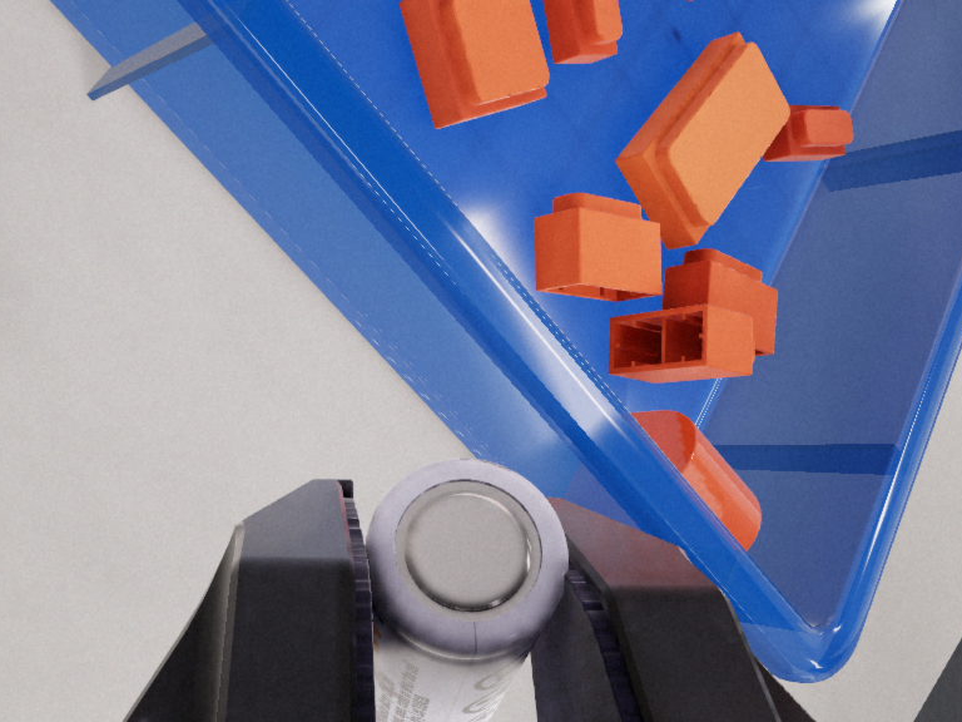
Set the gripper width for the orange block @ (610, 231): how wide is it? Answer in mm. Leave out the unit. 34
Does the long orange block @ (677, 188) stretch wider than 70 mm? no
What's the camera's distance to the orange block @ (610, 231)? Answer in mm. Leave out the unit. 316
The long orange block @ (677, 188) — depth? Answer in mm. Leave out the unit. 339
